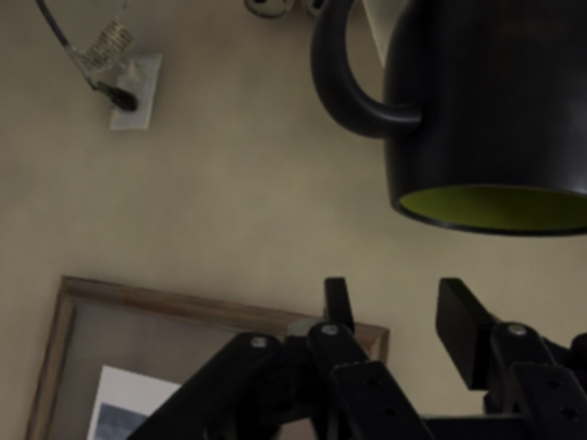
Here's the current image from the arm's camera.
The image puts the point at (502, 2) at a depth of 5.8 inches.
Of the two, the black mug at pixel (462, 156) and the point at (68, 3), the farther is the point at (68, 3).
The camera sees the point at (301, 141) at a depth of 22.8 inches.
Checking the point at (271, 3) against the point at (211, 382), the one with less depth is the point at (211, 382).
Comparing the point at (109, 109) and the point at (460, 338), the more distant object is the point at (109, 109).
